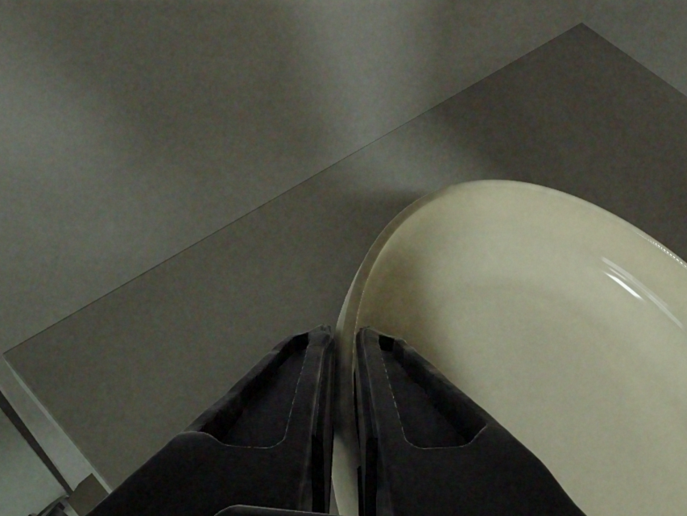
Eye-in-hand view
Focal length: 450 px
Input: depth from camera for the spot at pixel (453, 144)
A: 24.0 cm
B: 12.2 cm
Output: A
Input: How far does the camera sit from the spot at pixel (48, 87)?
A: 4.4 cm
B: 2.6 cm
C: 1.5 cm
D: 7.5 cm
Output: D
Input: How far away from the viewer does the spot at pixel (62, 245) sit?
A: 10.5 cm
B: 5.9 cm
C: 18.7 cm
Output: A
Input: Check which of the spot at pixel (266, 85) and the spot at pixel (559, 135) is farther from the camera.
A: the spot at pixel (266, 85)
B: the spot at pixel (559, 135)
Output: B
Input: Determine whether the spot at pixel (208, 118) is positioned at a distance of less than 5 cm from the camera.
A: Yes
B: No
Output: B
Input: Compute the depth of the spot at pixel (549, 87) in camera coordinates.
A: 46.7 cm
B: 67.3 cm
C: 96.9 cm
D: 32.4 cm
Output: D
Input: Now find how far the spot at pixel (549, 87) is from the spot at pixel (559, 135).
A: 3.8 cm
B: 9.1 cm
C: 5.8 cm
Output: C
